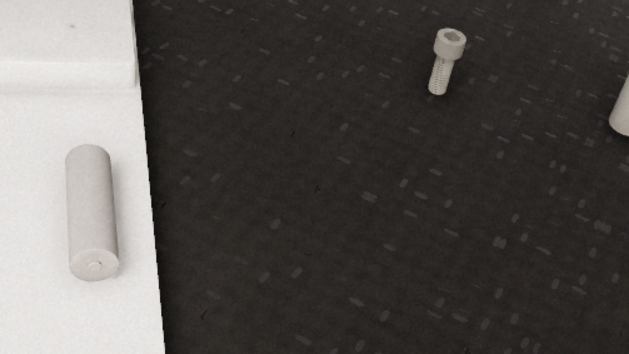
So is the grey cylinder seen at (93,230) further from the camera than 0.71 m, would you say?
[A] No [B] Yes
Answer:
[A]
how far is it the small bolt seen at (439,79) to the grey cylinder seen at (93,230)
[A] 0.29 m [B] 0.46 m [C] 0.18 m
Answer:
[C]
How much distance lies between pixel (408,68) and pixel (49,224), point to point?
[A] 0.09 m [B] 0.18 m
Answer:
[B]
Distance of pixel (218,310) from the lens?
[A] 2.80 m [B] 0.33 m [C] 1.37 m [D] 0.67 m
Answer:
[B]
depth from camera for the small bolt seen at (439,79)
[A] 0.43 m [B] 0.86 m
Answer:
[A]
